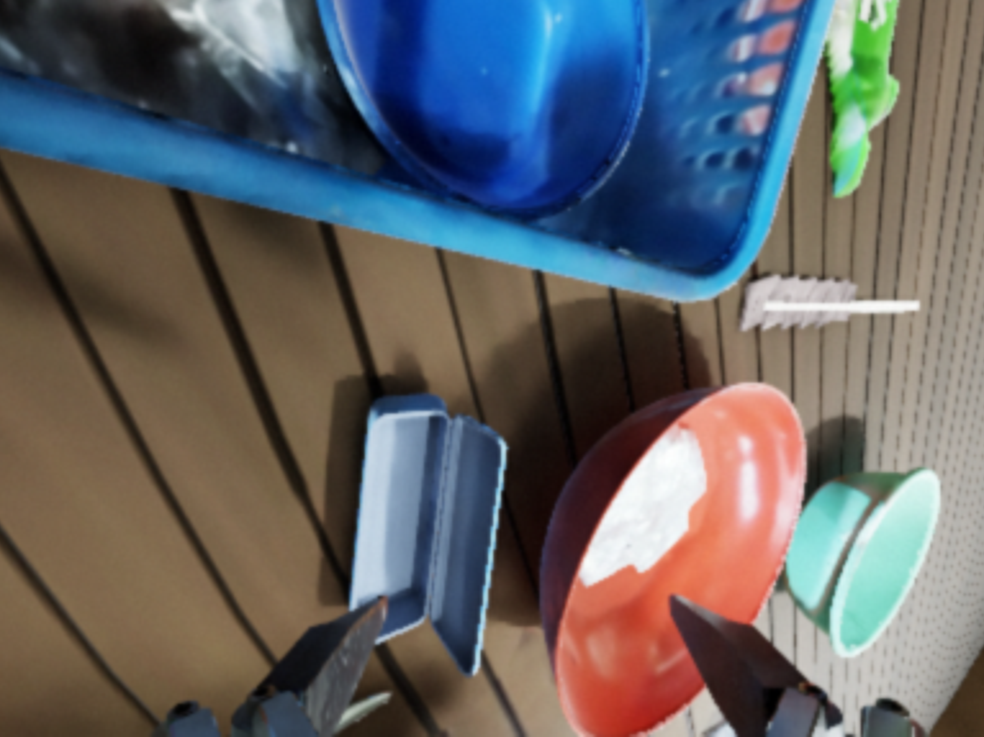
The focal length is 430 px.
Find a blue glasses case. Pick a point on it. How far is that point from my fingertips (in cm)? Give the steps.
Where the fingertips would meet: at (527, 588), depth ≈ 16.5 cm
Blue glasses case: at (391, 448), depth ≈ 27.2 cm
Ahead = object depth − fingertip depth = 27.2 − 16.5 = 10.7 cm
Right of the fingertips ≈ -8.4 cm
Down from the fingertips ≈ -3.4 cm
Total distance = √(ahead² + right² + down²) = √(10.7² + (-8.4)² + (-3.4)²) = 14.0 cm
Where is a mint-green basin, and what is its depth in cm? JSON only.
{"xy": [843, 568], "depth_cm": 49.6}
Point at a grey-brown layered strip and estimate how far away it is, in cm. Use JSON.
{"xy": [800, 309], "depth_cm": 46.5}
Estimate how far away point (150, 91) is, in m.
0.172
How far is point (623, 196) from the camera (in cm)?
28.4
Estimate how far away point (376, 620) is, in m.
0.141
